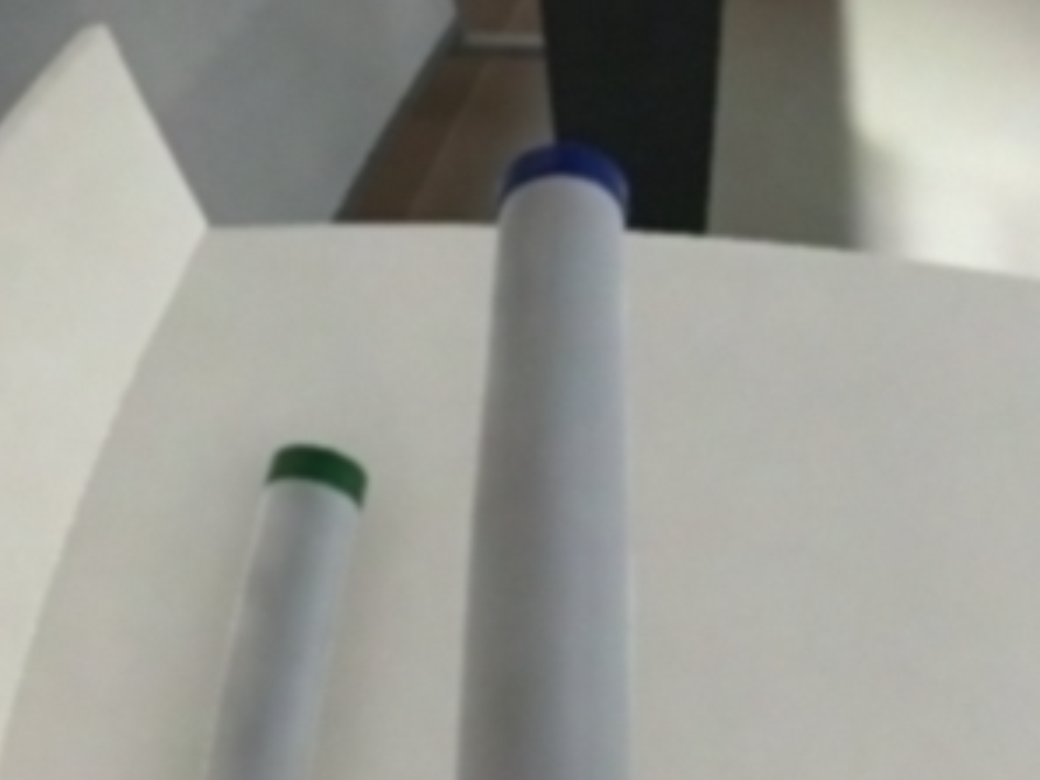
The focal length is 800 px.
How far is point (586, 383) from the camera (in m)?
0.087
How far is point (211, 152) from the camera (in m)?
0.649
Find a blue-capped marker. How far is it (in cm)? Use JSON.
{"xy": [530, 554], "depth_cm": 7.6}
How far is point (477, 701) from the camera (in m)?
0.072
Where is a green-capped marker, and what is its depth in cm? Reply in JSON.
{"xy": [292, 526], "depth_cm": 13.0}
